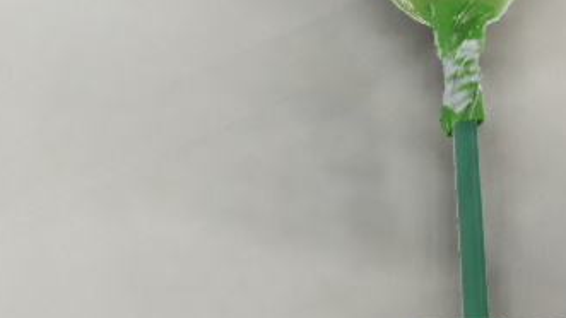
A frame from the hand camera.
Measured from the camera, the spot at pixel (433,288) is 13.9 cm away.
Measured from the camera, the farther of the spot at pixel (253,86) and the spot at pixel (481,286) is the spot at pixel (253,86).
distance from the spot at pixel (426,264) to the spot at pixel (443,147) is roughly 2.1 cm
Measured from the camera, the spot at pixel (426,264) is 14.1 cm away.
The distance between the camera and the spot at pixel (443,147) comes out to 15.1 cm.
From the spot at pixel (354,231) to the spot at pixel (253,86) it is 3.1 cm.
